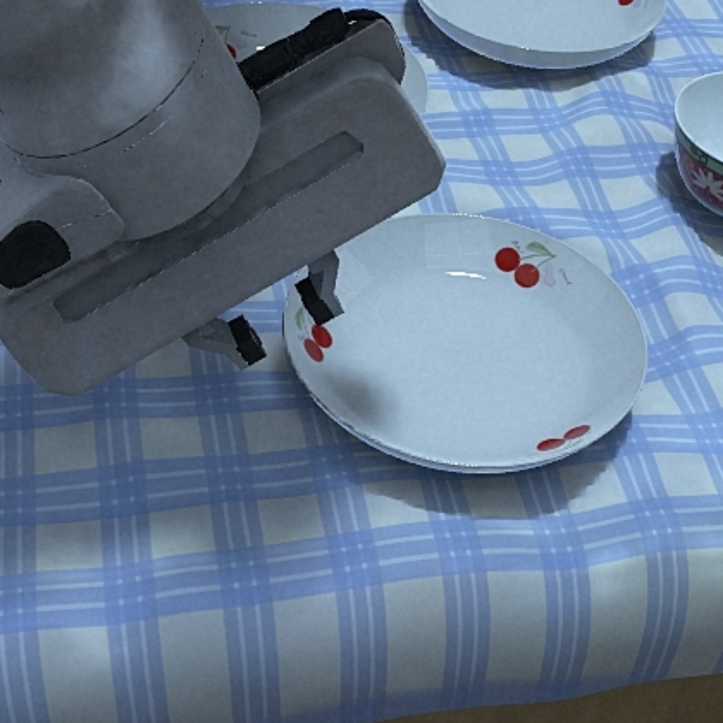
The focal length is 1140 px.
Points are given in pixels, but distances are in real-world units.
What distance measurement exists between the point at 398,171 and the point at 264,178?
58 millimetres

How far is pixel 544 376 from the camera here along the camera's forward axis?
0.613 metres

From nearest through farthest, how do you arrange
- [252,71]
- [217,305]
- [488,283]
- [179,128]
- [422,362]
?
[179,128]
[252,71]
[217,305]
[422,362]
[488,283]

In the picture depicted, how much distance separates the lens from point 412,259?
661mm

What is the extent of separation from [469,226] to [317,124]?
0.725 ft

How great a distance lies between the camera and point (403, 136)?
0.476m

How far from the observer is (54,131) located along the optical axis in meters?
0.400

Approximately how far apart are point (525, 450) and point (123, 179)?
0.251m

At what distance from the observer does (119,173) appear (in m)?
0.413

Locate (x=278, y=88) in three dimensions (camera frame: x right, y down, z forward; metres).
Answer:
(-0.032, -0.106, 0.458)

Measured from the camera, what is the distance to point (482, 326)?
2.094 feet

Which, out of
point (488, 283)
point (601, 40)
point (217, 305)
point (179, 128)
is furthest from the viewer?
point (601, 40)

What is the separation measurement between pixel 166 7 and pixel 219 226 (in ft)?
0.332

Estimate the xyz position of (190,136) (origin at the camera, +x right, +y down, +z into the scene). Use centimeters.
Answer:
(-6.0, -7.9, 41.6)

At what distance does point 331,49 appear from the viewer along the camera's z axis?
45.4cm

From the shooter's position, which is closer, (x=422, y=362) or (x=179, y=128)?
(x=179, y=128)

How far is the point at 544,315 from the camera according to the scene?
64.4 cm

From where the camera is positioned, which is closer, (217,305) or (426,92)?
(217,305)

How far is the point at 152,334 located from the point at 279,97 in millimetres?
117

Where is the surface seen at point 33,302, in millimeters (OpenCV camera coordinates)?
(-129, -23, 459)

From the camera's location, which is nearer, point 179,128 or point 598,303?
point 179,128

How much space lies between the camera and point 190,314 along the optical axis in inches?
19.74

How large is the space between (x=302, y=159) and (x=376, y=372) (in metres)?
0.165
